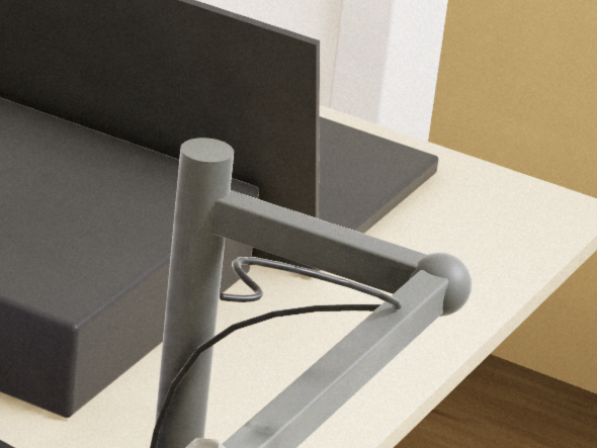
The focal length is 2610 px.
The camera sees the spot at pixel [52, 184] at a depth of 2.23m.
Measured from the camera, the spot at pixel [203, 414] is 1.73m away.
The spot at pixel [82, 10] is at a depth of 2.26m.
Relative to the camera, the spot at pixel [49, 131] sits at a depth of 2.32m.
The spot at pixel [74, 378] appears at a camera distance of 2.06m.
